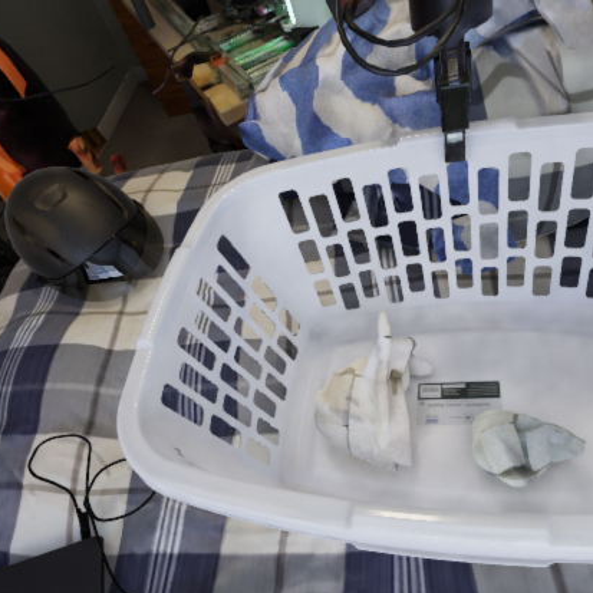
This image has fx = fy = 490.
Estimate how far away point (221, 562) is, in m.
0.602
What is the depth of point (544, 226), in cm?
72.5
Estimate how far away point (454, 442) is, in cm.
59.4
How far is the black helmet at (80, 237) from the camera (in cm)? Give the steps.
Actual size ≈ 21.9 cm
Edges: (57, 290), (106, 179)
Apparent size = sqrt((106 - 57)^2 + (290 - 179)^2) = 121 px
Depth = focal length * actual size / apparent size = 490 * 21.9 / 121 = 88.7 cm
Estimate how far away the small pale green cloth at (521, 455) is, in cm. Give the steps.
Actual size ≈ 7.5 cm
Edges: (511, 485), (534, 417)
Apparent size = sqrt((534 - 511)^2 + (485 - 417)^2) = 72 px
Depth = focal length * actual size / apparent size = 490 * 7.5 / 72 = 51.0 cm
